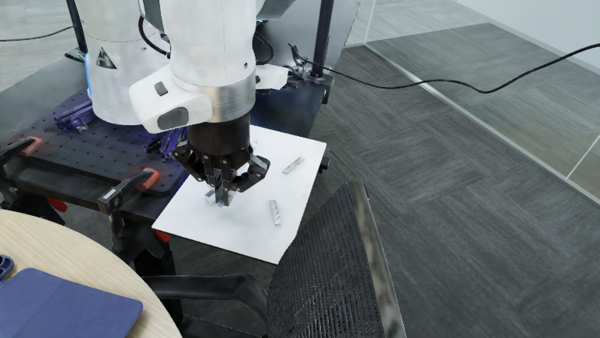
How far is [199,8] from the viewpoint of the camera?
1.067ft

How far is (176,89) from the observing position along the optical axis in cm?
39.3

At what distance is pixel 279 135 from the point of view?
766 millimetres

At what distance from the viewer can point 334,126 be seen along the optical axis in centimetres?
215.4

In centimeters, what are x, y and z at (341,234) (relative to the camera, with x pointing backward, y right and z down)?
(-41.0, 4.4, 6.9)

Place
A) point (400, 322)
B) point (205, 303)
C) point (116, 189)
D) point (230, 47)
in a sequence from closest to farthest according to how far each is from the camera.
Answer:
point (400, 322) < point (230, 47) < point (116, 189) < point (205, 303)

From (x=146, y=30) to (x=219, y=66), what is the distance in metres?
0.301

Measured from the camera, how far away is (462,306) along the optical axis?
1.400 metres

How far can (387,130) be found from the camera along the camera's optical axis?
2.186 metres

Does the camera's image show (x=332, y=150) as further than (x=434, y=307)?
Yes

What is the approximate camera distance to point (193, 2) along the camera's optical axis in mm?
322

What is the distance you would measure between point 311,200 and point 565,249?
110.5cm

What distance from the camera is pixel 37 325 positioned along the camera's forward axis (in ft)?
1.561

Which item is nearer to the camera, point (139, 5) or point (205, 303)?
point (139, 5)

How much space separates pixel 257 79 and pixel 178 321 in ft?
2.986

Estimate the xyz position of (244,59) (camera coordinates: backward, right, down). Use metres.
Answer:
(-0.384, -0.055, -0.107)

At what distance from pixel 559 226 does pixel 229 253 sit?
1.477m
